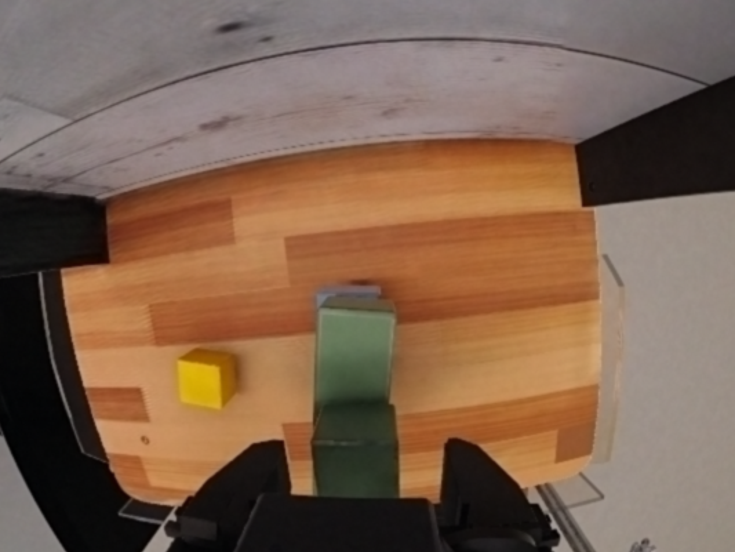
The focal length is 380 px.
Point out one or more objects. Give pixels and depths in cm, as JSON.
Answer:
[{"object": "green block", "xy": [363, 358], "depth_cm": 13.9}]

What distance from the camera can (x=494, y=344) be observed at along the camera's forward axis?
0.226 m

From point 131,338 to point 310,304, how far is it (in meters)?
0.139

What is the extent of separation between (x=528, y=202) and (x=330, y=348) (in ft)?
0.510

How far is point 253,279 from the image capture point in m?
0.228

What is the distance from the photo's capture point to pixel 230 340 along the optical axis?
0.761 feet

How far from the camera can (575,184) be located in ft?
0.703

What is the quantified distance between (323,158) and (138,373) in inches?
7.88

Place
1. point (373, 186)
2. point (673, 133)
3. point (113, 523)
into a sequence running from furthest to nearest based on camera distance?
point (113, 523), point (373, 186), point (673, 133)

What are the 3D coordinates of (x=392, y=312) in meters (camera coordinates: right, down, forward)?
(0.009, 0.013, 0.138)

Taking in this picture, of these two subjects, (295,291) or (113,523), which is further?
(113,523)

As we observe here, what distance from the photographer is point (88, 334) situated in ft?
0.777

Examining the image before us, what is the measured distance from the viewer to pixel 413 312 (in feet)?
0.741

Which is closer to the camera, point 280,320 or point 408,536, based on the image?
point 408,536

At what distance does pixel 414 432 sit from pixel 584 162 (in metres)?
0.206

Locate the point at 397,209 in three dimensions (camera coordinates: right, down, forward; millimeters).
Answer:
(18, -39, 220)

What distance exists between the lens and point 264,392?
0.769ft

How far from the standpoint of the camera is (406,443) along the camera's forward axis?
0.234 meters
